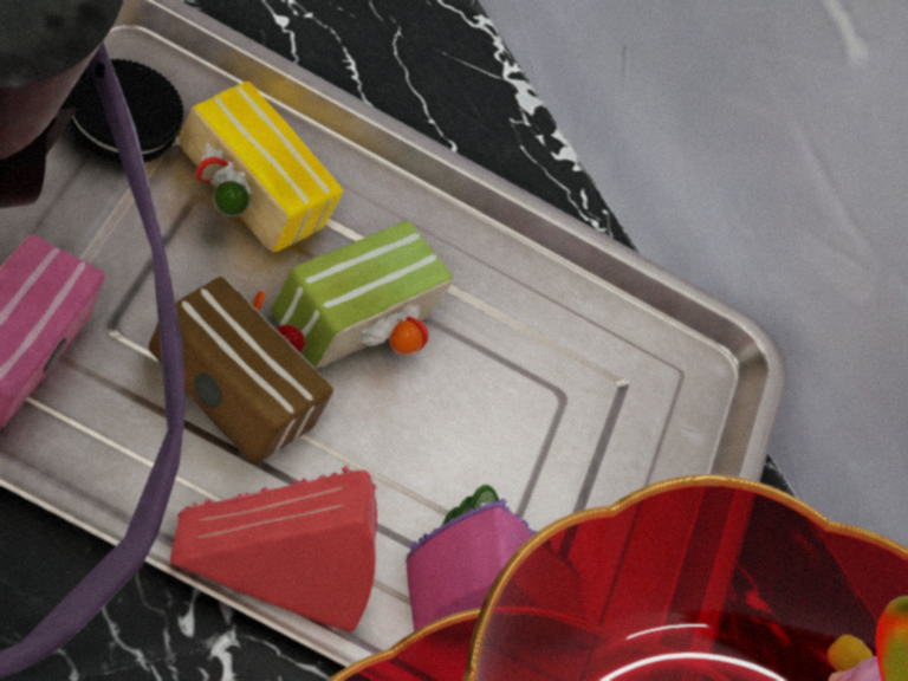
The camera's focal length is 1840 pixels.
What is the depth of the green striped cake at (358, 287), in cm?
73.2
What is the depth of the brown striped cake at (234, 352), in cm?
70.1
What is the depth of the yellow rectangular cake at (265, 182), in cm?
74.9
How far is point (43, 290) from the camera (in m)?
0.664
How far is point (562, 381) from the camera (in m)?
0.772
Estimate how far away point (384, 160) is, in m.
0.807
